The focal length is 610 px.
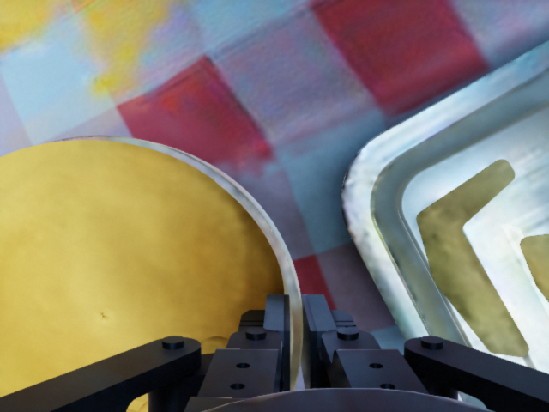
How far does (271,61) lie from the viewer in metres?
0.232

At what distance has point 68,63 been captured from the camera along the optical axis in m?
0.247

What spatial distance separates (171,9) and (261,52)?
0.039 m

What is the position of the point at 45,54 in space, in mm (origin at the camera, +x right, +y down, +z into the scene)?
(-93, -61, 248)

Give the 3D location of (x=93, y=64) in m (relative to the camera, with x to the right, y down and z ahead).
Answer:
(-0.072, -0.056, 0.245)

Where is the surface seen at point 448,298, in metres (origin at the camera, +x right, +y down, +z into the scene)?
(0.065, 0.034, 0.227)

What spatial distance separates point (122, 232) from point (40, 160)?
2.9cm

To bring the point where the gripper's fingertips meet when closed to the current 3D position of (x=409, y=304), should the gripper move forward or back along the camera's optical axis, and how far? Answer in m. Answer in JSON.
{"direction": "forward", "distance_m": 0.037}

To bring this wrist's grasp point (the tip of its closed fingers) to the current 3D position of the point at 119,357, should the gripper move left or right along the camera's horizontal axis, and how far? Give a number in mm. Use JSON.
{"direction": "left", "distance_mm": 38}

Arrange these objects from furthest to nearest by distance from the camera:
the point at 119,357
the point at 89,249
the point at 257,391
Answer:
the point at 89,249, the point at 119,357, the point at 257,391

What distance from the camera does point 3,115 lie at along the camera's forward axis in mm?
254

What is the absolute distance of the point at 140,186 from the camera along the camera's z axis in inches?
6.71

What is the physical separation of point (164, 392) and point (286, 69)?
0.457ft

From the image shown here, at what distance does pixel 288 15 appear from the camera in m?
0.229

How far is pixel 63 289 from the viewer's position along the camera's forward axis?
18.3cm

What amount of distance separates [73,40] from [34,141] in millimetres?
44

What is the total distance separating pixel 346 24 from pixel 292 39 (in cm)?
2.0

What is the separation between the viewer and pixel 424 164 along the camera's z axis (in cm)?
22.3

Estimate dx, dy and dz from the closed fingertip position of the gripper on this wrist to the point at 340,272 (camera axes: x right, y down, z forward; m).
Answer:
(0.019, -0.012, 0.058)

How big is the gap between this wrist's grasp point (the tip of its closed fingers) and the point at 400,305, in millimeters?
54

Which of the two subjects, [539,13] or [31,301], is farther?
[539,13]

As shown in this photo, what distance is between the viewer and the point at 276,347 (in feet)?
0.437

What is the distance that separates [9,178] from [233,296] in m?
0.072

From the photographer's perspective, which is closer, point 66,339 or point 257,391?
point 257,391

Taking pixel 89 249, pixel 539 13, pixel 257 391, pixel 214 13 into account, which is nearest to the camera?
pixel 257 391

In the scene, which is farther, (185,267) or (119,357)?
(185,267)

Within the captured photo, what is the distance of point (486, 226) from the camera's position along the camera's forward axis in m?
0.223
